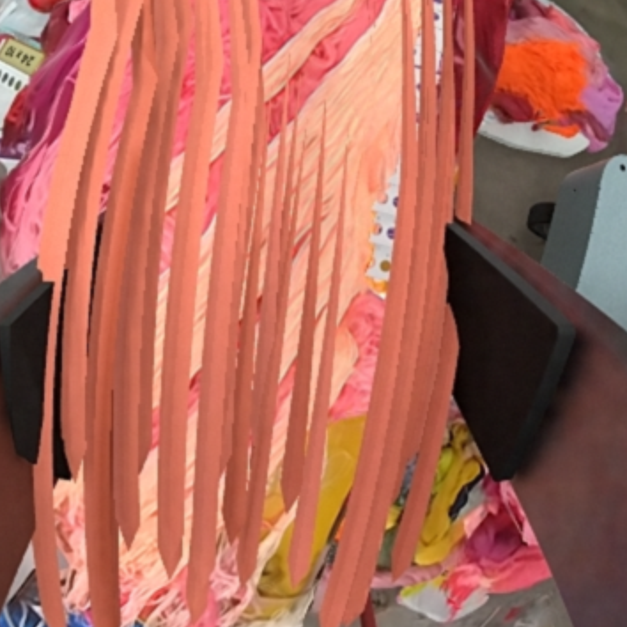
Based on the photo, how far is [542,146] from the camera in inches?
33.36

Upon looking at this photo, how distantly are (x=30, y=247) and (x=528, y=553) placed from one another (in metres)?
1.149

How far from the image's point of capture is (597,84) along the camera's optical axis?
751 millimetres

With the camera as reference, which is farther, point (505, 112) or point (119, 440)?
point (505, 112)

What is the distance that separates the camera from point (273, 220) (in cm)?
8.3

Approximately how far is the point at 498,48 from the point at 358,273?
275mm

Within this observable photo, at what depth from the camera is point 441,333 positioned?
3.14 inches

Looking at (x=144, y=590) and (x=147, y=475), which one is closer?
(x=147, y=475)

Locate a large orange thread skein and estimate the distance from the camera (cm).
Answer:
(117,404), 6.2 cm

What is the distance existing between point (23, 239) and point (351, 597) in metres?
0.334

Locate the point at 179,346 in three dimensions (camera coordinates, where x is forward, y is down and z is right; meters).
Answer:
(0.068, 0.006, -0.022)

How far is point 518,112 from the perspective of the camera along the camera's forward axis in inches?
31.69

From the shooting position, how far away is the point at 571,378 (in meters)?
0.046

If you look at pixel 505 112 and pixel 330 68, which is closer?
pixel 330 68

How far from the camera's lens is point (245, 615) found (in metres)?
0.386

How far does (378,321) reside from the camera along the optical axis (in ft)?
1.159

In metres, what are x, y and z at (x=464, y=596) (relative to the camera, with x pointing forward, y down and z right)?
(0.948, 0.790, 0.436)

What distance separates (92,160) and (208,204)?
0.710ft
